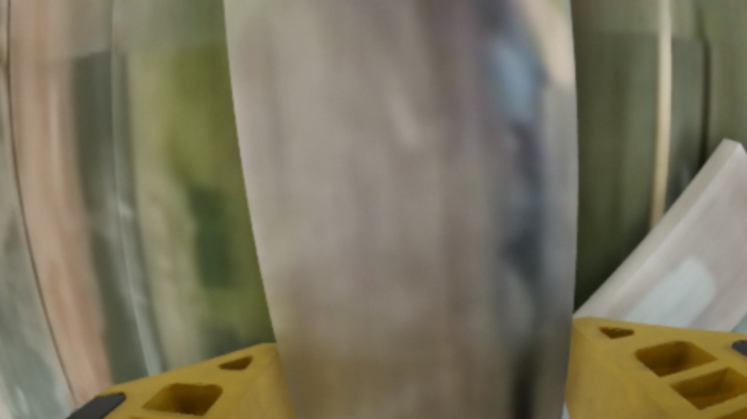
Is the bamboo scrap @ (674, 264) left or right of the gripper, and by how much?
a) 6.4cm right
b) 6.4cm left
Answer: a)
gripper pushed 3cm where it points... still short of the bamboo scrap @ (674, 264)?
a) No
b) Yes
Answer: a)
